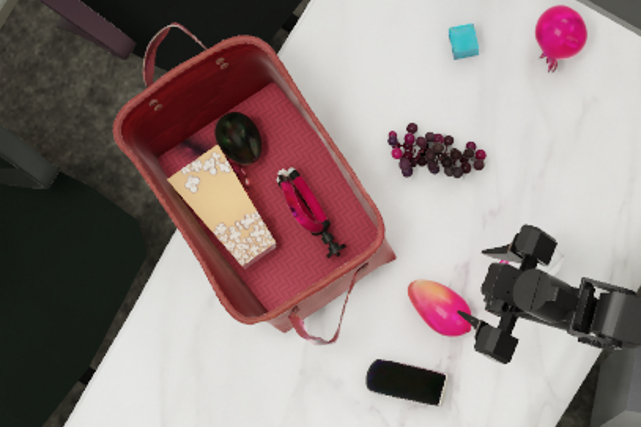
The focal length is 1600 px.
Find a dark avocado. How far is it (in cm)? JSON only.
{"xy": [238, 129], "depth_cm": 242.9}
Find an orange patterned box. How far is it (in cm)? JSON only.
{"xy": [243, 237], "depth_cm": 241.9}
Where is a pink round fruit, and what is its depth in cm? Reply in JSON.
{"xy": [564, 43], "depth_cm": 243.6}
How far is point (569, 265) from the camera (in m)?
2.478
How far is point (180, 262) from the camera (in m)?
2.485
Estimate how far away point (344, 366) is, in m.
2.468
